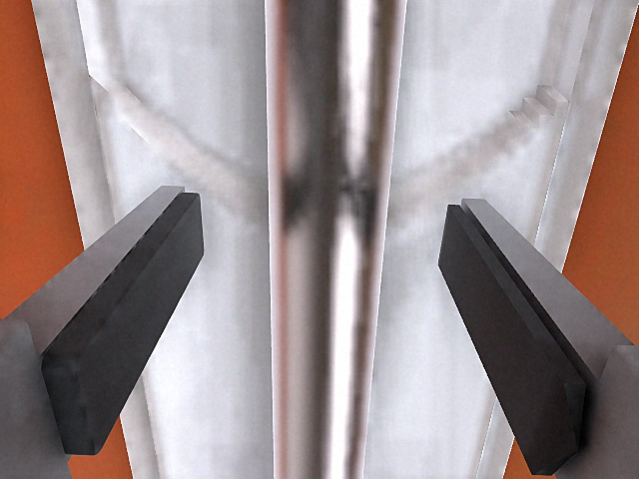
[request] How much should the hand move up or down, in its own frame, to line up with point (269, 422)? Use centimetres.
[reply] 6.3 centimetres down
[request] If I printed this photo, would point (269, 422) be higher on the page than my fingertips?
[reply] no
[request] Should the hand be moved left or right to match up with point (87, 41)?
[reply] left
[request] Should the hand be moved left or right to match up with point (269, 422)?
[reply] left
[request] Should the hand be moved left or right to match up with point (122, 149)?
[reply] left
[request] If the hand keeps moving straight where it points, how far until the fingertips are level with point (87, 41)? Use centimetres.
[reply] 1.6 centimetres
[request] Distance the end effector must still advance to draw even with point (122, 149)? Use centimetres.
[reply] 1.5 centimetres
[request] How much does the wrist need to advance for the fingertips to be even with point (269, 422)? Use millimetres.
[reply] 13 millimetres
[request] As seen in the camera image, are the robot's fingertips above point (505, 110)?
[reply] no
